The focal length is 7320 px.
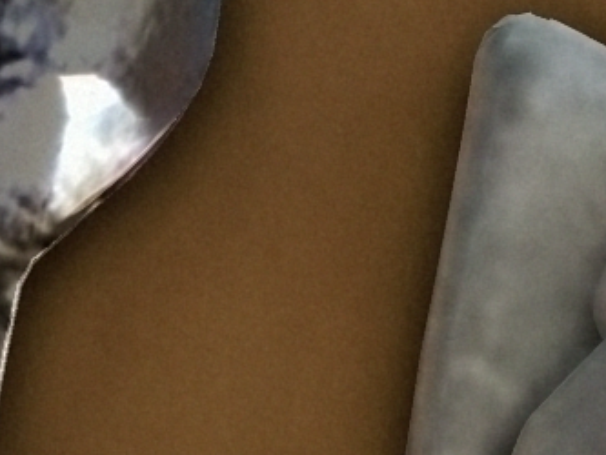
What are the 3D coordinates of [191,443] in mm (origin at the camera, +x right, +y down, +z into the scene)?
(-12, 23, 769)

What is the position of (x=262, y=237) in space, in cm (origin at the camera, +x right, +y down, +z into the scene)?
(-0.4, 0.1, 77.9)

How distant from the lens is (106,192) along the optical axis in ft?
2.52

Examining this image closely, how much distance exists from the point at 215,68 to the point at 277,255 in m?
0.02

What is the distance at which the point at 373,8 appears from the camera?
31.12 inches

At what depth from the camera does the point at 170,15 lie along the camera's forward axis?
781mm

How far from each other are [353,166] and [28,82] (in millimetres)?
36

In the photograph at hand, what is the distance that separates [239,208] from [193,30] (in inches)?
0.77

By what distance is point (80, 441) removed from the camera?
0.77 metres

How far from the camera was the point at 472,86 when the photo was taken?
30.47 inches

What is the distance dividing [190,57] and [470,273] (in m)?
0.04

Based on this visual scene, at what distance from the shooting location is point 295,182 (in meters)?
0.78

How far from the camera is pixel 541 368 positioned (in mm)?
764

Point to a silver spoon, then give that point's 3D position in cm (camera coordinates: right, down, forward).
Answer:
[13,71], at (-3.1, -1.7, 78.1)

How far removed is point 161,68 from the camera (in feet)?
2.55
